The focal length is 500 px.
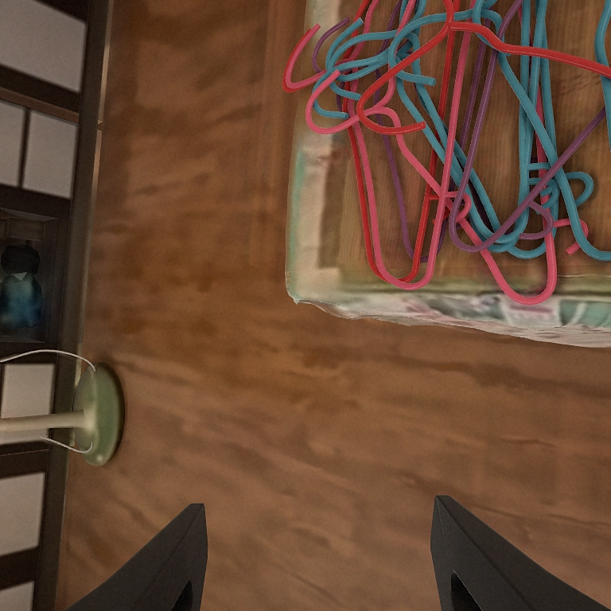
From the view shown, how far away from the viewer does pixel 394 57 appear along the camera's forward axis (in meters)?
0.47

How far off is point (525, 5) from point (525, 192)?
0.15m

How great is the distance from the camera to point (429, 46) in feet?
1.36

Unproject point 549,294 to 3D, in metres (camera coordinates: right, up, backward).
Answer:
(0.190, 0.008, -0.389)

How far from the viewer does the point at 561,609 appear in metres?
0.06

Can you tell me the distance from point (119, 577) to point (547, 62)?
18.01 inches

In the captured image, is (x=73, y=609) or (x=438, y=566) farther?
(x=438, y=566)

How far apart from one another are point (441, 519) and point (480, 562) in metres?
0.02

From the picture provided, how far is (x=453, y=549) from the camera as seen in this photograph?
91 mm

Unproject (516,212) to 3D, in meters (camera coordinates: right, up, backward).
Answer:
(0.167, 0.074, -0.394)

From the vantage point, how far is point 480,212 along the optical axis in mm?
434

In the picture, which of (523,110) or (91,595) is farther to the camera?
(523,110)

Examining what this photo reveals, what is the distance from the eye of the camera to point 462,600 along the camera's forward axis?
0.09m

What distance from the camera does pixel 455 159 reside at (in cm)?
43.7

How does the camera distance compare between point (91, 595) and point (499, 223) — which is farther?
point (499, 223)

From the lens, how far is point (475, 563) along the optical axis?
8.0 centimetres

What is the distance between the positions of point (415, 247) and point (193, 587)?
40.4cm
